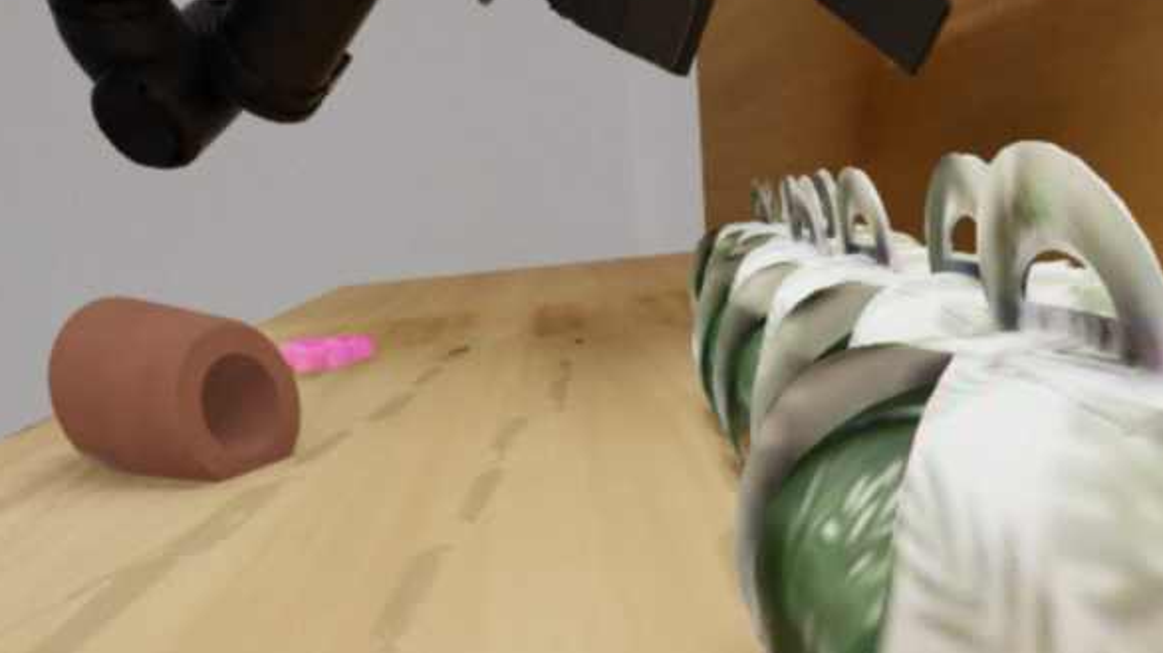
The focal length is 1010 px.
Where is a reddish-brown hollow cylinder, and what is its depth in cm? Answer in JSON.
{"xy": [173, 411], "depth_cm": 32.8}
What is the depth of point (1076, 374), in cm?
10.1
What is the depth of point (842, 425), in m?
0.146
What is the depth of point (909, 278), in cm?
18.4
